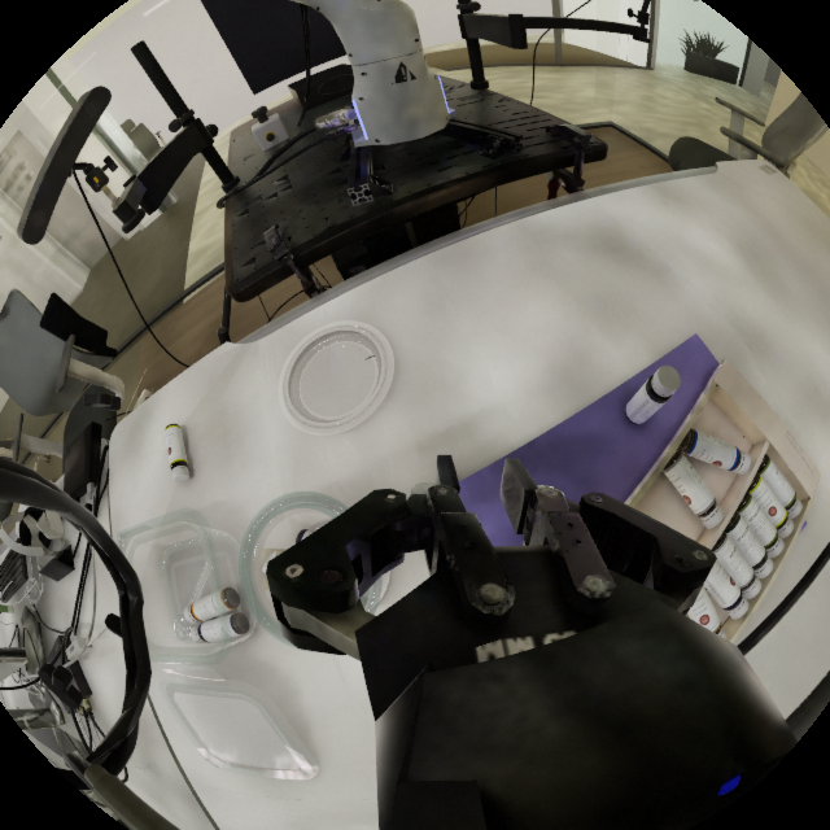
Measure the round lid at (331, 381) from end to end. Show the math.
Actual size ≈ 13.4 cm
Edge pixels: (290, 422), (381, 332)
Size in pixels = √((381 - 290)² + (422 - 332)²) = 128 px
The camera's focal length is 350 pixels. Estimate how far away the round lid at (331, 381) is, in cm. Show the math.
Distance = focal length · actual size / size in pixels = 350 · 13.4 / 128 = 36.6 cm
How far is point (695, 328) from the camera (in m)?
0.29
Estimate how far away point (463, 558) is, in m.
0.08
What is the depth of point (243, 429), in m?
0.37
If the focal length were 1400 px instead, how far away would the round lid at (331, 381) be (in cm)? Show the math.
Distance = focal length · actual size / size in pixels = 1400 · 13.4 / 128 = 146.6 cm
